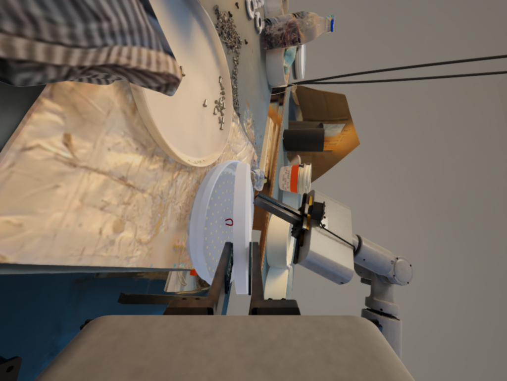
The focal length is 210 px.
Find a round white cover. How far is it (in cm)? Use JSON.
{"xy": [239, 235], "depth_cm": 20.4}
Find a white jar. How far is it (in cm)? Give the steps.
Position in the image: (295, 182)
Edges: (290, 191), (292, 165)
Apparent size = √((292 − 290)² + (191 − 165)²) = 26 px
True size ≈ 9.9 cm
Distance from the camera = focal length × true size / apparent size = 210 × 9.9 / 26 = 80.0 cm
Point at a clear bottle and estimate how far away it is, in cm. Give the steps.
Position in the image: (286, 27)
Edges: (260, 36), (325, 23)
Apparent size = √((325 − 260)² + (36 − 23)²) = 66 px
True size ≈ 13.9 cm
Distance from the camera = focal length × true size / apparent size = 210 × 13.9 / 66 = 44.2 cm
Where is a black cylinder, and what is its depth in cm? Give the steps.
Position in the image: (293, 142)
Edges: (282, 140), (324, 140)
Apparent size = 324 − 282 = 42 px
True size ≈ 15.0 cm
Distance from the camera = focal length × true size / apparent size = 210 × 15.0 / 42 = 75.0 cm
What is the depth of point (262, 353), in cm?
8.8
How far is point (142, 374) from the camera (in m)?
0.080
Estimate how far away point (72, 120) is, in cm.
12.8
